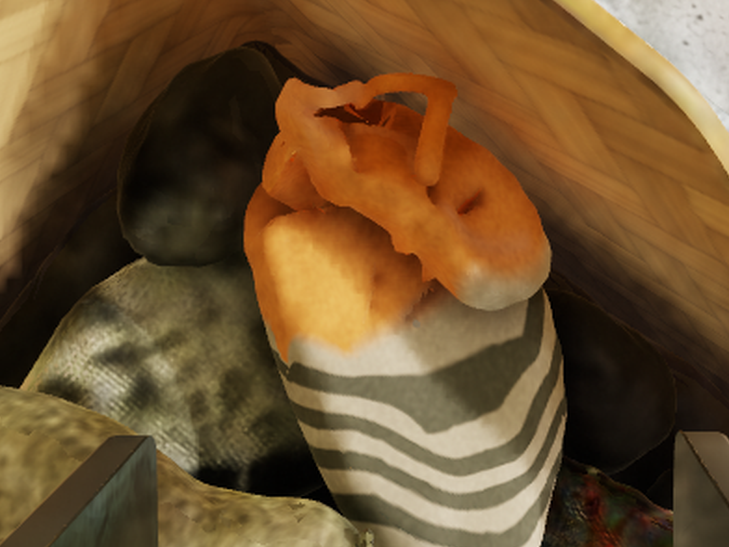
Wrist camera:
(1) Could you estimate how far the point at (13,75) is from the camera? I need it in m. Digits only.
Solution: 0.168
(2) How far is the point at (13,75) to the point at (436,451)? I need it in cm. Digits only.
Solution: 10.8
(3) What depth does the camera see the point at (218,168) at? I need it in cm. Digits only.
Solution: 19.2
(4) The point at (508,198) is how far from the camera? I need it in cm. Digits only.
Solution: 18.3
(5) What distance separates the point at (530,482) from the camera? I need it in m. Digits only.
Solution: 0.198
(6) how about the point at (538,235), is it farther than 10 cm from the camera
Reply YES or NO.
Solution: YES.
